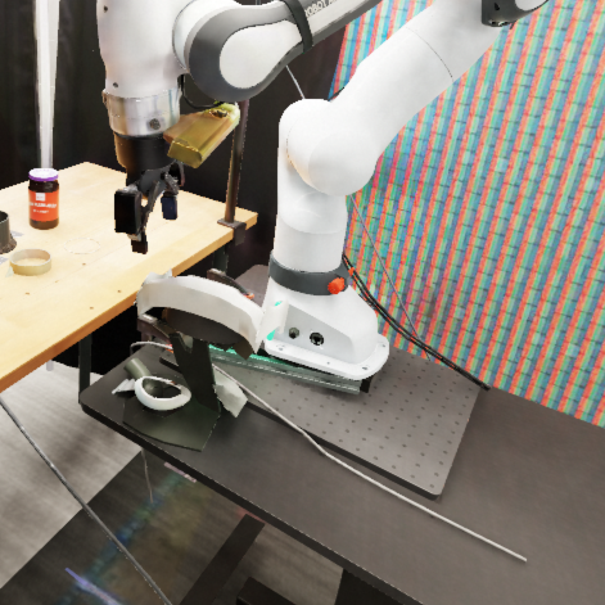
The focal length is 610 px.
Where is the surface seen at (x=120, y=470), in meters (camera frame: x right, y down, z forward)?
(-0.576, 0.506, 1.914)

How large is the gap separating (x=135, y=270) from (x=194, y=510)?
899mm

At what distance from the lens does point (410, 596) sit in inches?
30.15

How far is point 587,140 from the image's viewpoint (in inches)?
59.94

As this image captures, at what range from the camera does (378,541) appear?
2.687ft

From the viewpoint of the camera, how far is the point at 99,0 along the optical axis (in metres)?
0.60

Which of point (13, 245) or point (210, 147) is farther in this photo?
point (13, 245)

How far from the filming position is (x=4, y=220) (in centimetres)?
123.3

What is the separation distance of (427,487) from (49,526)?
4.043ft

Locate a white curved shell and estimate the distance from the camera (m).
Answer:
(202, 319), 0.850 m

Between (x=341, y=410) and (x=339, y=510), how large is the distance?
17.9cm

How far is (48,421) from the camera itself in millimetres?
2013

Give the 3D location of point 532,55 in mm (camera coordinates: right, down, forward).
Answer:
(521, -586, 1480)

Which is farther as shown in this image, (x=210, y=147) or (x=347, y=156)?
(x=347, y=156)

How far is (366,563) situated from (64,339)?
1.862ft

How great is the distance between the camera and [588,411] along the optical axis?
178.0cm

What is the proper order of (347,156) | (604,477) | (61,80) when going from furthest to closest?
1. (61,80)
2. (604,477)
3. (347,156)

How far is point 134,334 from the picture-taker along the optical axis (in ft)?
6.80
